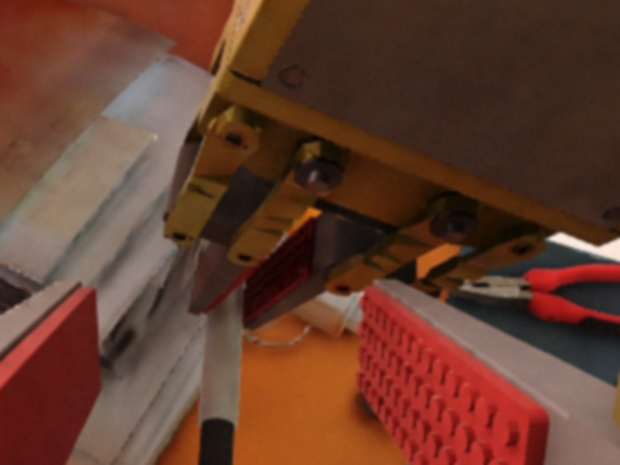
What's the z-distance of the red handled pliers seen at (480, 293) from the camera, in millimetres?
403
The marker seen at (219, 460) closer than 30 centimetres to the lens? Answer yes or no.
Yes.
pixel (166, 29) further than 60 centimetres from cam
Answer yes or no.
No.
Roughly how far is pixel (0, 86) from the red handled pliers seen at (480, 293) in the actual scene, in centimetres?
34.2
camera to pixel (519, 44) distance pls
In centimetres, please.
8.5
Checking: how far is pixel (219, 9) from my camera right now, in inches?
15.7
